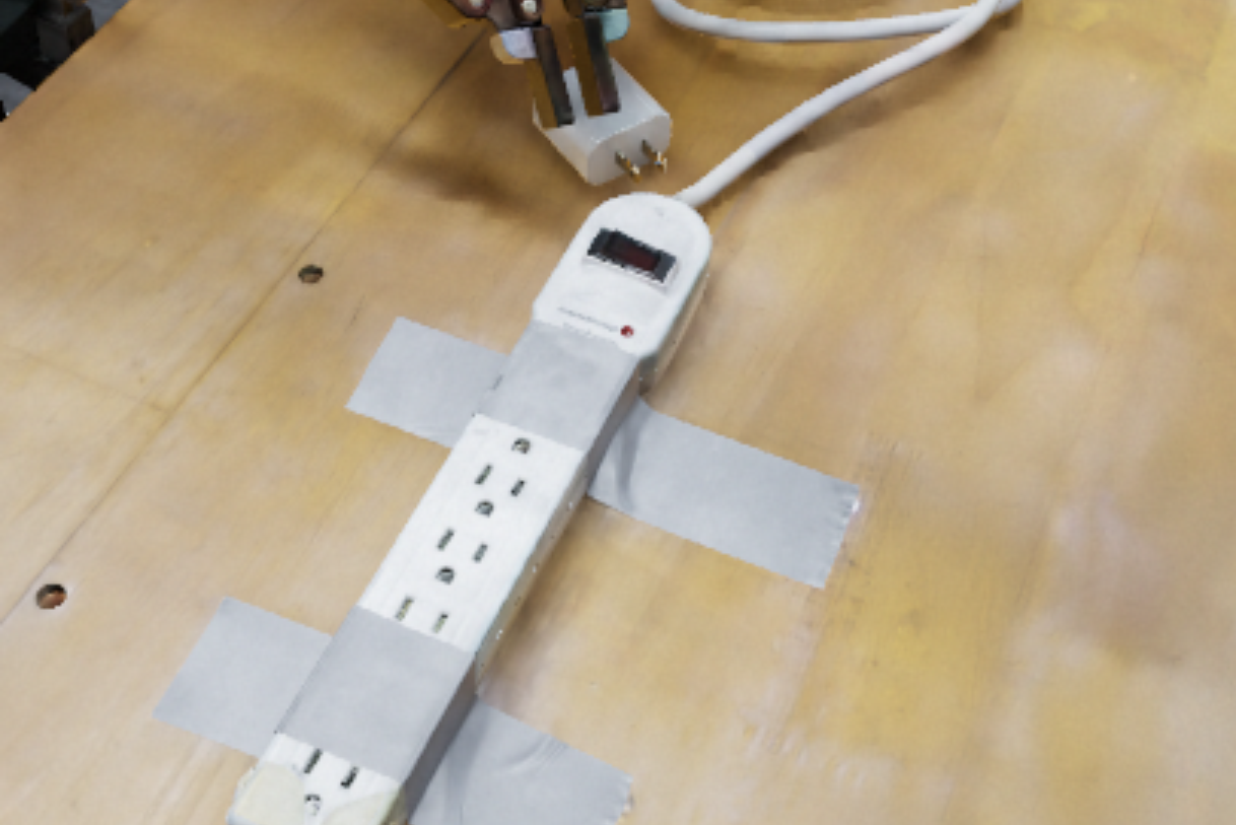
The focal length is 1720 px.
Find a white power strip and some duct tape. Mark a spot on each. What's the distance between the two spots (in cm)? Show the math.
White power strip: pixel (485, 567), depth ≈ 55.9 cm
Duct tape: pixel (379, 713), depth ≈ 52.2 cm
Difference across the image ≈ 4.7 cm
Depth difference = 55.9 − 52.2 = 3.7 cm
Distance = √(difference across the image² + depth difference²) = √(4.7² + 3.7²) = 6.0 cm
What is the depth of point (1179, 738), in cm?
58.1
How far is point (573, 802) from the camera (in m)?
0.541
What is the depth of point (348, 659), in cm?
53.2
